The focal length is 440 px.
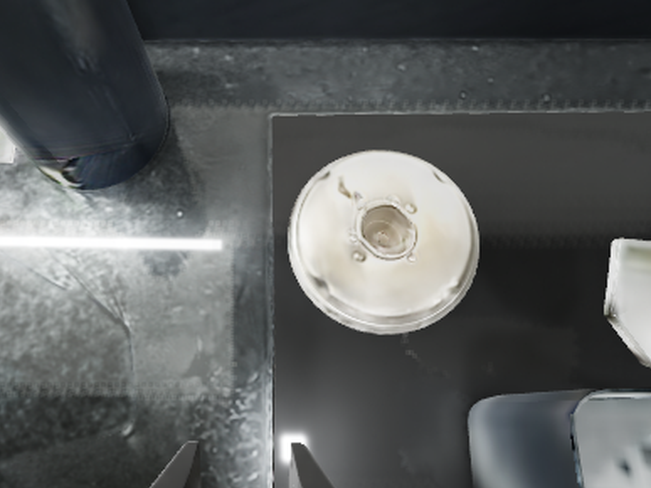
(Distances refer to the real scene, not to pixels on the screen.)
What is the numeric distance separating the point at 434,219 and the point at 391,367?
0.347 feet

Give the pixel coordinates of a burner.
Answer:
[382, 238]

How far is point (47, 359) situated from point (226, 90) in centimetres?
24.5

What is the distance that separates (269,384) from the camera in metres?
0.296

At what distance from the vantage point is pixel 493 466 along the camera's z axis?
262 millimetres

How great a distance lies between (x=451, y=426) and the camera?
0.996ft

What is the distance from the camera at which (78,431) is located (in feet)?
0.878

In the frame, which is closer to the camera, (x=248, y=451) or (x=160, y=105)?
(x=248, y=451)

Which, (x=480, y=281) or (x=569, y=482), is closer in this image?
(x=569, y=482)

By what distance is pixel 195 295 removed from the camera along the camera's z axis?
0.998 feet

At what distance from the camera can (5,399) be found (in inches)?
10.42

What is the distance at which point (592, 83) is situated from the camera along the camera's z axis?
39.7 centimetres

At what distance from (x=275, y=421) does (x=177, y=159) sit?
0.204 m

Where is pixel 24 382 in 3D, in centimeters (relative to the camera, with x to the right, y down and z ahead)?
(-20.8, 9.6, 26.9)

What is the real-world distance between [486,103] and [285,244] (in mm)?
196

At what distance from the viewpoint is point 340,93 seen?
36.5 centimetres

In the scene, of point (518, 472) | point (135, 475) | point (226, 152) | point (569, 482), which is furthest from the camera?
point (226, 152)

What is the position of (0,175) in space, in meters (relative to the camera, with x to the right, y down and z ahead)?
(-0.254, -0.054, 0.304)
